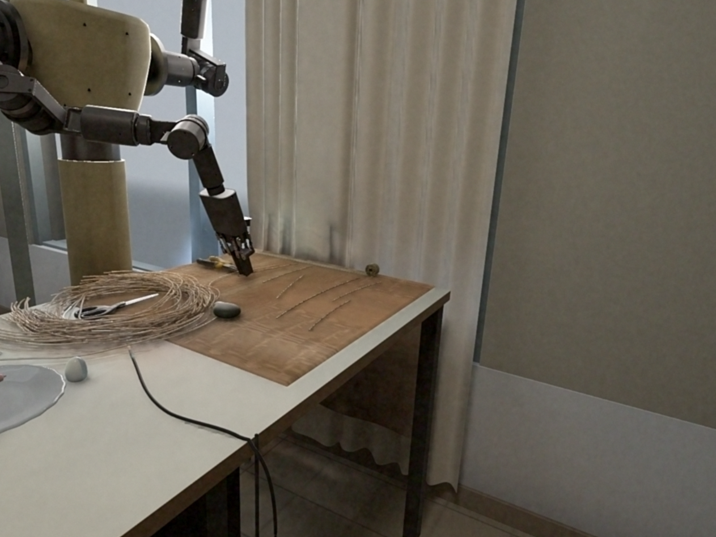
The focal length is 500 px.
1. Estimate the distance from the camera to the green measuring tape seen at (374, 269). No need to be exact. Tell me briefly.
4 feet from the camera.
2. From where the camera stands, is the black handled scissors seen at (92, 309) or pixel (519, 149) closer? Tell me briefly.
Should be the black handled scissors seen at (92, 309).
3. How far would I have to move to get from the black handled scissors seen at (92, 309) to the green measuring tape seen at (374, 269) in a straight line? No need to be exact. Tell me briefly.
Roughly 2 feet.
4. Which has more distance from the camera: pixel (100, 54) or pixel (305, 532)? Answer in a sentence.
Pixel (305, 532) is the more distant one.
5. depth from camera for pixel (17, 192)
No need to be exact. Tell me briefly.
Approximately 5 feet.
6. Which is at less depth: pixel (9, 55) or pixel (588, 352)? Answer in a sentence.
That would be pixel (9, 55).
